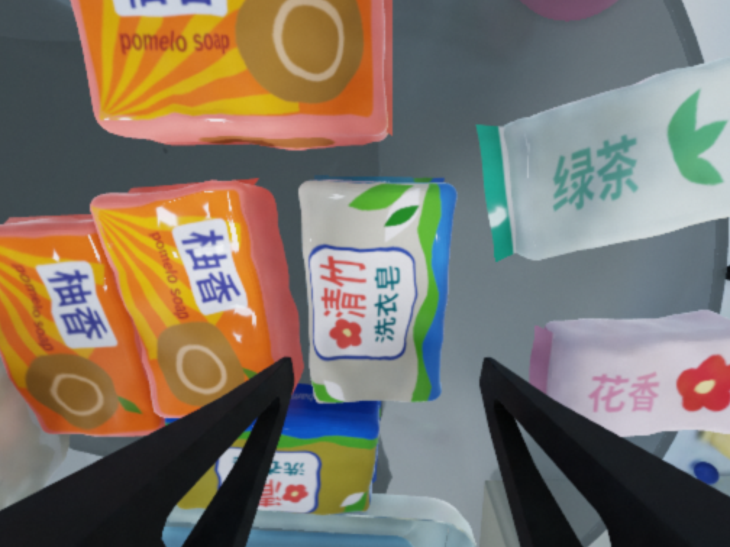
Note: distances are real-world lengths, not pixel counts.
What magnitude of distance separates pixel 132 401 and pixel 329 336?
102 millimetres

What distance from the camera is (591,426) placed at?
0.058 m

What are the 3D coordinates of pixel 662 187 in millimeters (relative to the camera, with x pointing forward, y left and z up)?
(97, -123, 35)

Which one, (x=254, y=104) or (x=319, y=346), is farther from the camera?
(x=319, y=346)

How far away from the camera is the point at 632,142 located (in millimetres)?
96

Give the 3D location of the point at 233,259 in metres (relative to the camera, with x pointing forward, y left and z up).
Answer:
(0.120, 0.052, 0.006)

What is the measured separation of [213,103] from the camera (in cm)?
10.3

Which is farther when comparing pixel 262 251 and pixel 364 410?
pixel 364 410

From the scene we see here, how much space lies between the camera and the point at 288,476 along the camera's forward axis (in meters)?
0.155

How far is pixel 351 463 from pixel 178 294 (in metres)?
0.121

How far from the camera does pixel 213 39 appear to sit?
0.098 metres

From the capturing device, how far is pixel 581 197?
0.341 feet

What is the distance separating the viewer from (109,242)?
124mm

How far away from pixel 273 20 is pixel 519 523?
176 mm

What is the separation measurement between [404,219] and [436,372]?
7.5 centimetres

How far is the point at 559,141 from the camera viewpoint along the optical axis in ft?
0.324

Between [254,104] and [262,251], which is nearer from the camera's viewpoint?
[254,104]
